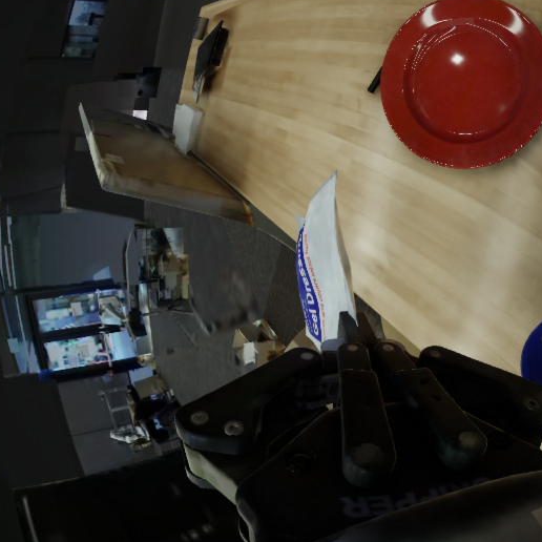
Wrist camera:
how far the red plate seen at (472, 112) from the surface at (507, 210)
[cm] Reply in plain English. The 3D distance between the red plate seen at (472, 112) and the surface at (507, 210) comes to 13.6cm.
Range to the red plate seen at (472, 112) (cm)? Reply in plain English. Measured from the camera, the red plate seen at (472, 112) is 32.0cm away.
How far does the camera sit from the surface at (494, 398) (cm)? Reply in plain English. From where the picture was taken, the surface at (494, 398) is about 9.3cm away.
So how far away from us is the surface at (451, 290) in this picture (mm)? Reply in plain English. The camera sees the surface at (451, 290) at a depth of 393mm.
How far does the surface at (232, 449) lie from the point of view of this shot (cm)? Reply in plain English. The estimated depth of the surface at (232, 449) from the camera is 7.2cm.
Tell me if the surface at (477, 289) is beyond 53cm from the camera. no
